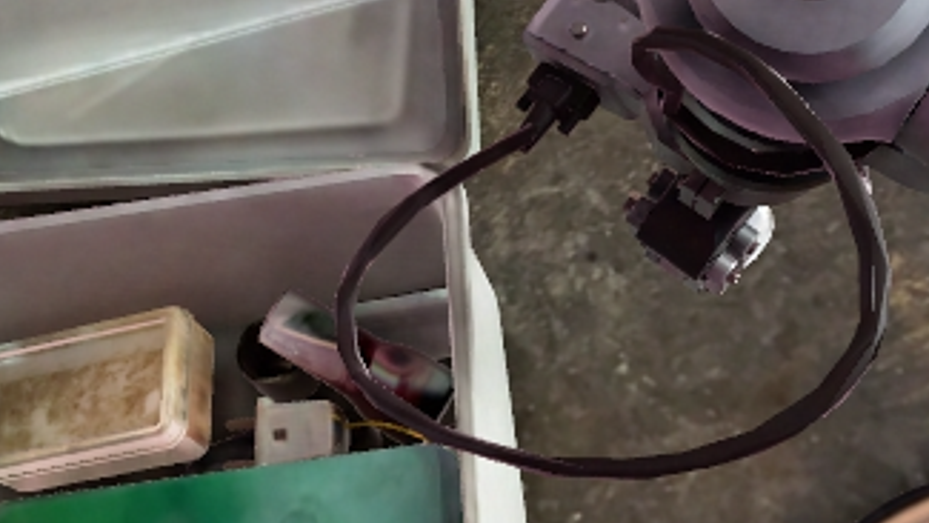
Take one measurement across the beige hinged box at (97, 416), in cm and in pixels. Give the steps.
True size ≈ 6.3 cm
Endpoints: (80, 325), (109, 476)
Size in the image = sqrt((109 - 80)^2 + (476 - 325)^2) = 154 px
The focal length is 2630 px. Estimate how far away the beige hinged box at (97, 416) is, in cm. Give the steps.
Depth = focal length * true size / size in the image = 2630 * 6.3 / 154 = 107.6 cm
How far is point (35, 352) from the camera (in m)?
1.097
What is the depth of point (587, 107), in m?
0.828
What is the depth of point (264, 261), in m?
1.069
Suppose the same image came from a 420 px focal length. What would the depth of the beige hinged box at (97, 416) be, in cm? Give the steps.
Depth = focal length * true size / size in the image = 420 * 6.3 / 154 = 17.2 cm
